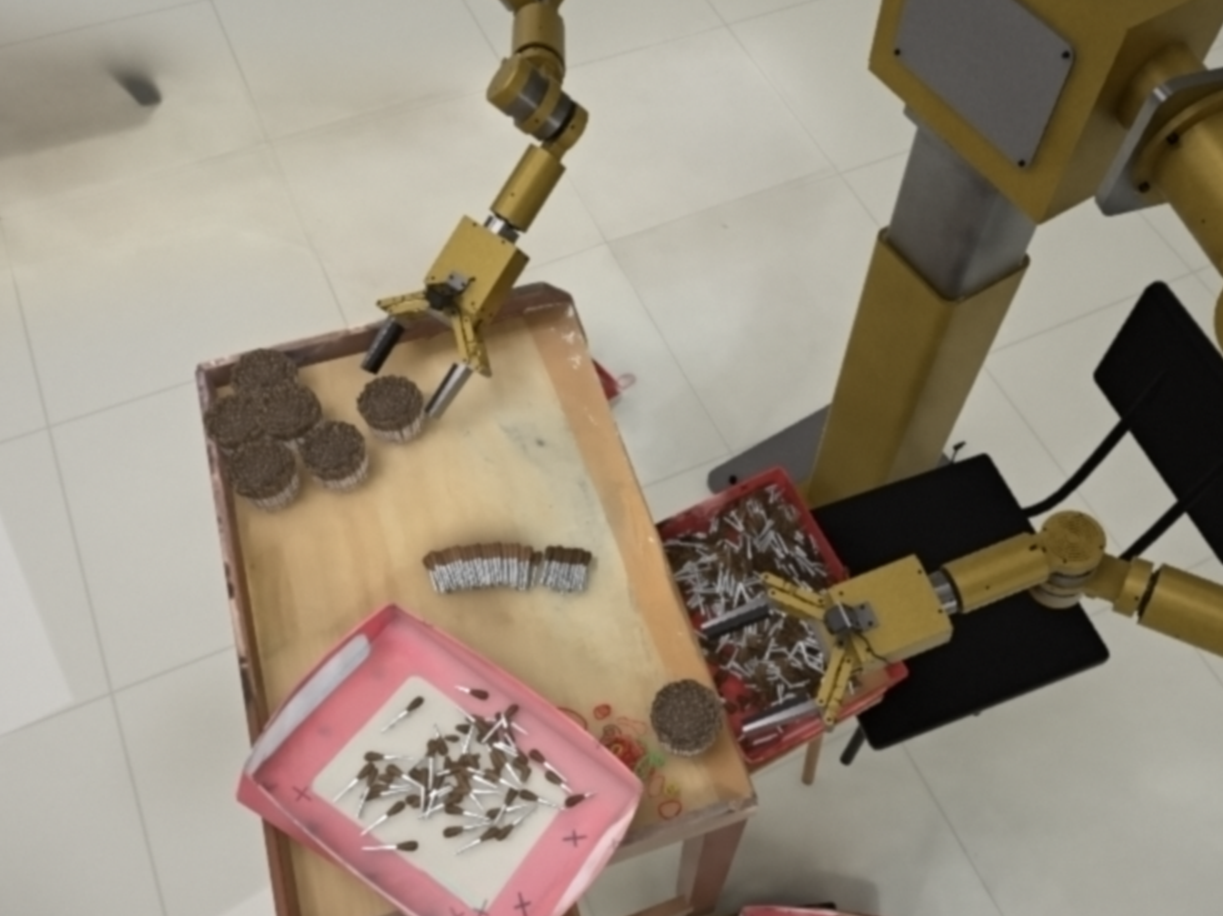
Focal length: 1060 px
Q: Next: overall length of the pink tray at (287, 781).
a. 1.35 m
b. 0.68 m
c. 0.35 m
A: c. 0.35 m
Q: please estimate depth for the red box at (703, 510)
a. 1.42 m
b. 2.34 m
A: a. 1.42 m
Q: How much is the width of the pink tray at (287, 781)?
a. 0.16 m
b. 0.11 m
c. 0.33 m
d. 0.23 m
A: d. 0.23 m
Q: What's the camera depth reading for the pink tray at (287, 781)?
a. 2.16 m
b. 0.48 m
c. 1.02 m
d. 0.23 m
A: c. 1.02 m
